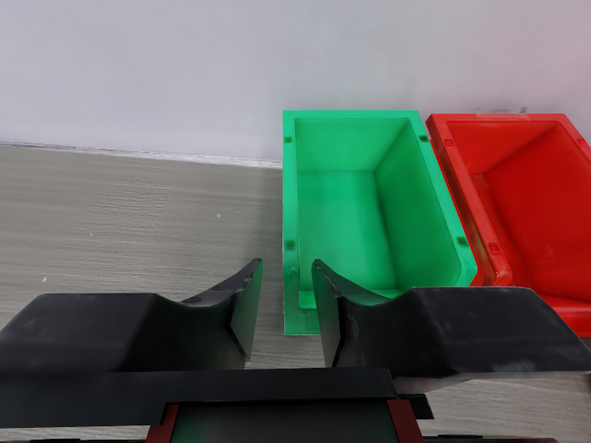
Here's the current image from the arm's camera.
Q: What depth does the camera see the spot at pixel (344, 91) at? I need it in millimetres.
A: 192 mm
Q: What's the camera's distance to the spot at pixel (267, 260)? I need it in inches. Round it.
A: 8 in
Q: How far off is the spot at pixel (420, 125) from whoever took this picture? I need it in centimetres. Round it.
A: 17 cm
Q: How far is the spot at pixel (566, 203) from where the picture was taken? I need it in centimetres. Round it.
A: 18 cm
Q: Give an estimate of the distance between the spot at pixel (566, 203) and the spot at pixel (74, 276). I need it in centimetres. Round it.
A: 45 cm
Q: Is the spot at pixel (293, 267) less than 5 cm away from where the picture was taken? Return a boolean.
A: false
